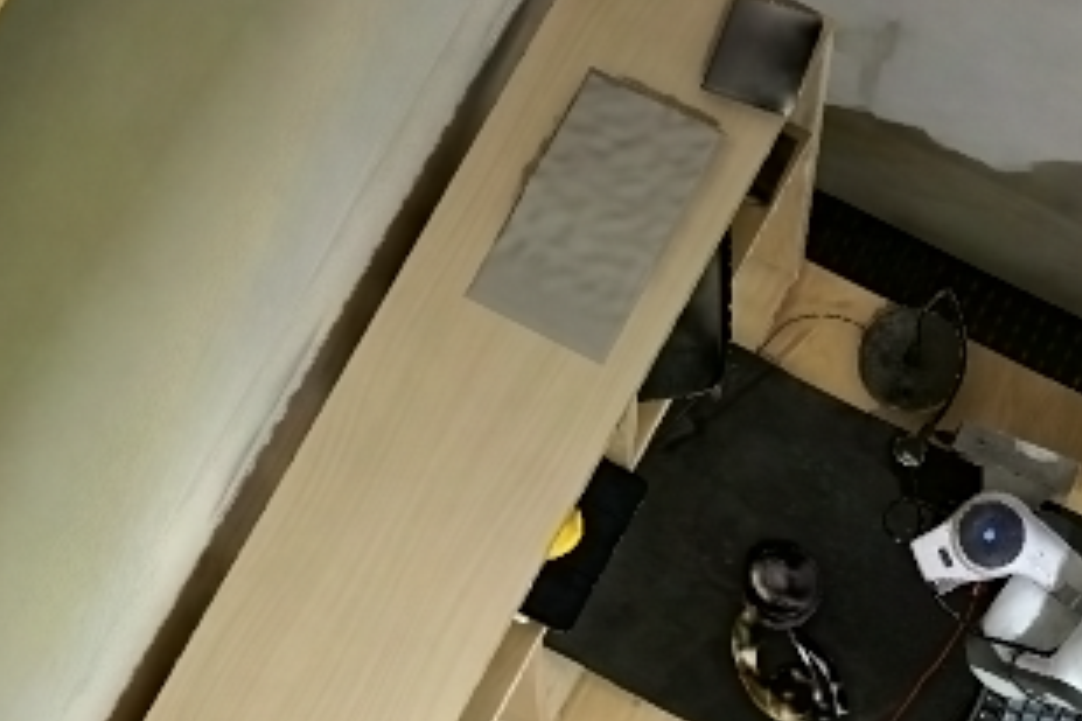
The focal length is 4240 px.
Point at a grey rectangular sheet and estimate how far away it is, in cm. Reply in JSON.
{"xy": [579, 218], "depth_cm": 394.5}
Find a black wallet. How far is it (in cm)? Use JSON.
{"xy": [772, 82], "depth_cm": 398.4}
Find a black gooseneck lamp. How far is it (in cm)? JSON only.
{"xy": [912, 351], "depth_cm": 465.7}
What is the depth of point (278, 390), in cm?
387.4
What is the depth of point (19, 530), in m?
3.217
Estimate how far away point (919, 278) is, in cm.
554.5
